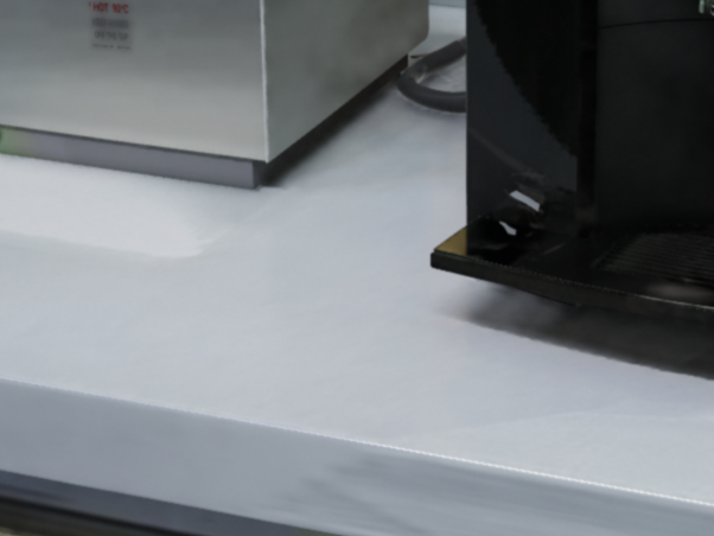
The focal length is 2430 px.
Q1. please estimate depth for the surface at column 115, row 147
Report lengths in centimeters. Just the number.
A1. 129.5

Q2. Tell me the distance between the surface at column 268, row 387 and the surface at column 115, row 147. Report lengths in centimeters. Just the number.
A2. 28.1

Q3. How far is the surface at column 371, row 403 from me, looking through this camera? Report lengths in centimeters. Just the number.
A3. 103.9

